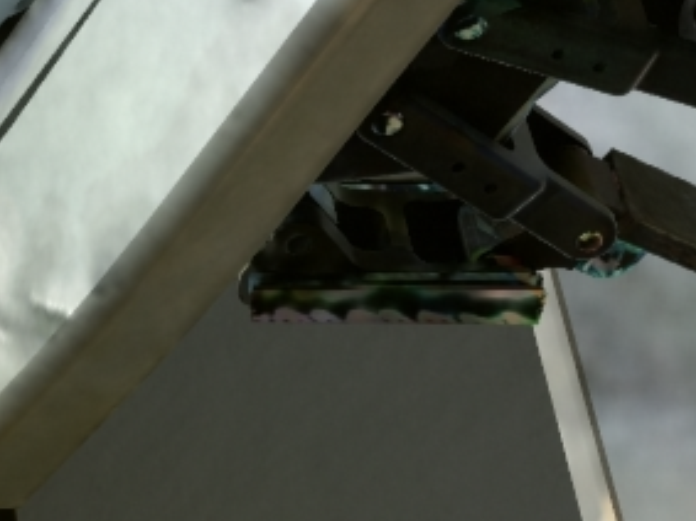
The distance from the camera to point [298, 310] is 0.498 meters.
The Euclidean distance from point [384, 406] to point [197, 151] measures 1.950 meters.
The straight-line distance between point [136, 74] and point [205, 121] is 0.017 meters.
